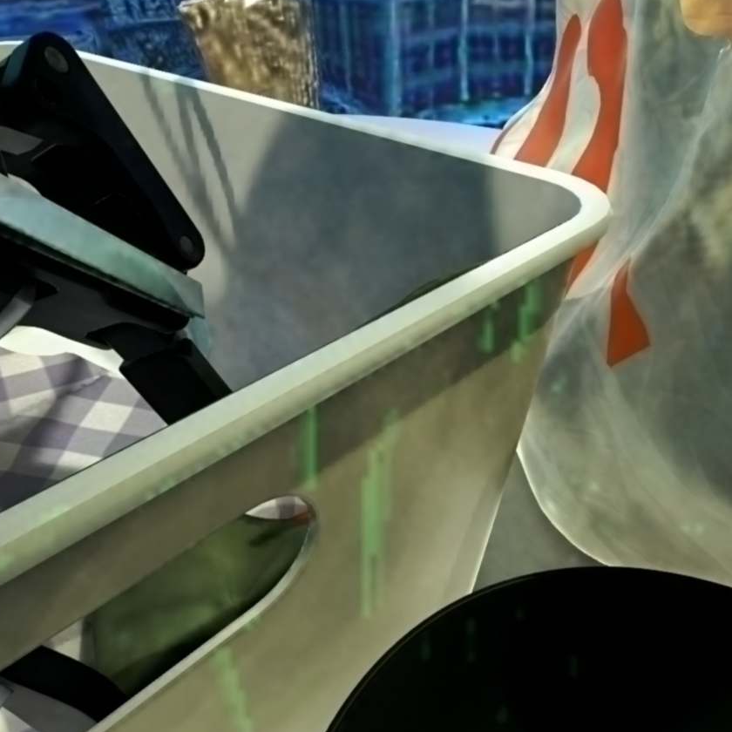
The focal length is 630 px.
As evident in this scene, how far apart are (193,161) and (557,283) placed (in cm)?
19.4

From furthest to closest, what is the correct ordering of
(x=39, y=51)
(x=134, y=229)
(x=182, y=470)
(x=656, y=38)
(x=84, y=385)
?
(x=84, y=385), (x=656, y=38), (x=134, y=229), (x=39, y=51), (x=182, y=470)

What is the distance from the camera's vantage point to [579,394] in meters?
0.21

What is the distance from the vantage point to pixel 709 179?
0.14 m

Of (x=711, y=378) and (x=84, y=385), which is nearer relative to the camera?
(x=711, y=378)

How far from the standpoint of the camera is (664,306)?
0.16m

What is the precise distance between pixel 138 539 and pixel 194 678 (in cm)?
4.2

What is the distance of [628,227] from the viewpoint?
19.6 centimetres

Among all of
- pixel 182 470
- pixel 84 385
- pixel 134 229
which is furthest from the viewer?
pixel 84 385

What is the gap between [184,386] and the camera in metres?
0.16

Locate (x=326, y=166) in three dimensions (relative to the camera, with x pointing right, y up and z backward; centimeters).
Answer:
(-1.4, 6.9, -22.4)

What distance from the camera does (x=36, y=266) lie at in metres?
0.12

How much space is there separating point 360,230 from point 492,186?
57 millimetres

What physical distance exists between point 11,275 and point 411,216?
11.8cm

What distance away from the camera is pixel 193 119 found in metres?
0.27

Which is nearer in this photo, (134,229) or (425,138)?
(134,229)

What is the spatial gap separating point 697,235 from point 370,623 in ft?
0.41

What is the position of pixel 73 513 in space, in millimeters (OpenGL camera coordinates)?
(-34, -17, -74)

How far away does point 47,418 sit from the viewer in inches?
9.93

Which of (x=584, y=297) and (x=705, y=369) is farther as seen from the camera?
(x=584, y=297)

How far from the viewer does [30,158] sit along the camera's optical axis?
5.93 inches

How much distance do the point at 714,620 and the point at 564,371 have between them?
8.4cm

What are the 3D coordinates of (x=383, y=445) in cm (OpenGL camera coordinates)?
(0.4, -1.6, -12.6)
